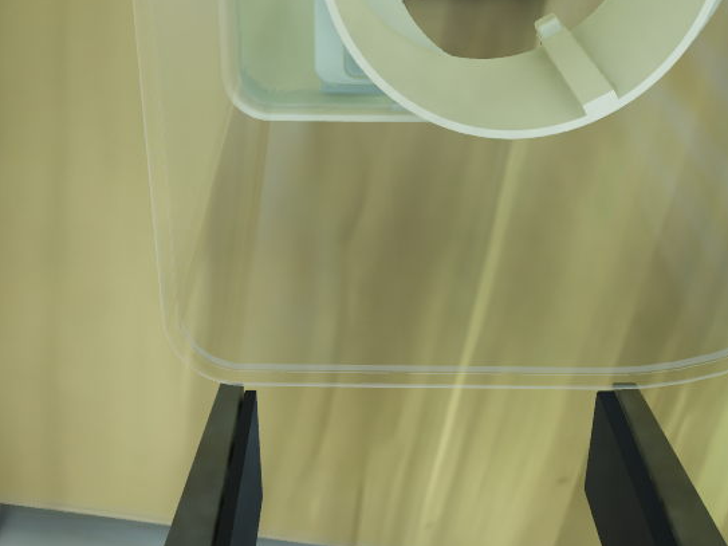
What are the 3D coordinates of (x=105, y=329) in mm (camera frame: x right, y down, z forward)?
(-134, 29, 488)

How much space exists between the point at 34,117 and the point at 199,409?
6.98 inches

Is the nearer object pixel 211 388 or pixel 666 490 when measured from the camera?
pixel 666 490

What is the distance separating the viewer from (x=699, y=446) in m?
0.523

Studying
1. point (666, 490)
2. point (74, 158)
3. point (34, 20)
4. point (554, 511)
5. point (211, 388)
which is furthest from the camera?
point (554, 511)

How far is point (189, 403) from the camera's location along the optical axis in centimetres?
51.0

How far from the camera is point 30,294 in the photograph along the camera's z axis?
478 mm

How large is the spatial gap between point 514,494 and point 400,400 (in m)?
0.092

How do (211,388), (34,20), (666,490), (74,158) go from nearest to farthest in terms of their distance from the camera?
(666,490)
(34,20)
(74,158)
(211,388)

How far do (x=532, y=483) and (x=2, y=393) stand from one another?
295 mm

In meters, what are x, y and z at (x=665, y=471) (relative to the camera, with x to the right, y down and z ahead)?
(0.046, 0.031, 0.147)

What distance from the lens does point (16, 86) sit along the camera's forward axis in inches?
16.79

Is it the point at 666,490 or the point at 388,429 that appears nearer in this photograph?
the point at 666,490

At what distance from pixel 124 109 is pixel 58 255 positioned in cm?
8.6

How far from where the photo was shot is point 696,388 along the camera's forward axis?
50.5cm

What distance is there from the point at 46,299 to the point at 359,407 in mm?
173

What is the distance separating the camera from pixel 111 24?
413mm

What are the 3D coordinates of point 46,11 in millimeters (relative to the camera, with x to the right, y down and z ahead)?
(-140, -115, 410)

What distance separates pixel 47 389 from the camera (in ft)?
1.659

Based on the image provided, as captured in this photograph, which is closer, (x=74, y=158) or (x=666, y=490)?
(x=666, y=490)

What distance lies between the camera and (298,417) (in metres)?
0.514

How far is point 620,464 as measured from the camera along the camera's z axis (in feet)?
0.500

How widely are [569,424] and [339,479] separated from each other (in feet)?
0.429
